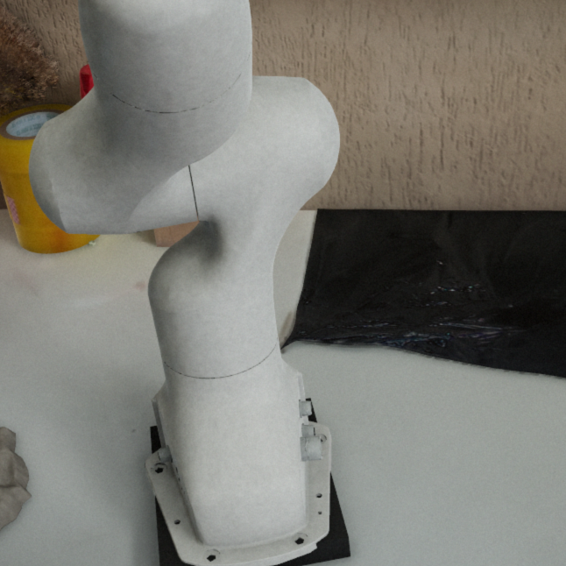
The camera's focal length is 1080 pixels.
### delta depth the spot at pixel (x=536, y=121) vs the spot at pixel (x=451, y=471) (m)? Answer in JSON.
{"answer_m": 0.33}

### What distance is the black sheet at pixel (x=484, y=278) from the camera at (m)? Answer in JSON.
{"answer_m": 1.32}

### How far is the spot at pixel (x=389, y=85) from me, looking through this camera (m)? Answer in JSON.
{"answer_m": 1.39}

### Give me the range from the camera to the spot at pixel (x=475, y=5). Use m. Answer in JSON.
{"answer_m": 1.31}

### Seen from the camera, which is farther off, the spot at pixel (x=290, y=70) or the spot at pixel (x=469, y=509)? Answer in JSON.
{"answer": "spot at pixel (x=290, y=70)"}

